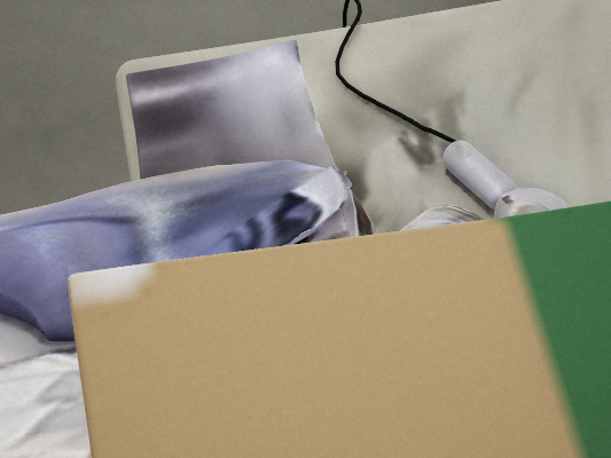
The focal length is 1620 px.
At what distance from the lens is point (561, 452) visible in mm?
785

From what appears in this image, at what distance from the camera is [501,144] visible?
1.523 metres

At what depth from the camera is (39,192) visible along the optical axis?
6.691 feet

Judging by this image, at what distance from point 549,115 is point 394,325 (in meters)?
0.751

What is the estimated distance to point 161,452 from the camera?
0.795 metres

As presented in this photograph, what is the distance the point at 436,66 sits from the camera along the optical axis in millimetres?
1586

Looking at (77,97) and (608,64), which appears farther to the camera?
(77,97)

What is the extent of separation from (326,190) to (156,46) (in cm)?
82.8

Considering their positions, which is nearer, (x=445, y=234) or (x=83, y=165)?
(x=445, y=234)

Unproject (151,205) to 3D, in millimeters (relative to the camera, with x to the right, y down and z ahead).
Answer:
(-134, -21, 1420)

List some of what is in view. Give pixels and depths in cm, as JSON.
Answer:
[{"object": "white handheld gadget", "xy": [494, 191], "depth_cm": 145.7}, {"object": "glossy grey rectangular sheet", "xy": [259, 91], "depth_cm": 151.3}]

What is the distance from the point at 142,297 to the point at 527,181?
0.717 m

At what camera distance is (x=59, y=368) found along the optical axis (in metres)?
1.295

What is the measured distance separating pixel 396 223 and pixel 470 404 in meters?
0.680

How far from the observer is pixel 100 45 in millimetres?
2185

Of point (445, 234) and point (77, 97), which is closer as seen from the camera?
point (445, 234)

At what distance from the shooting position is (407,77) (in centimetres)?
158.1

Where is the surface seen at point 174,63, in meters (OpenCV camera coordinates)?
(-0.129, -0.163, 1.601)
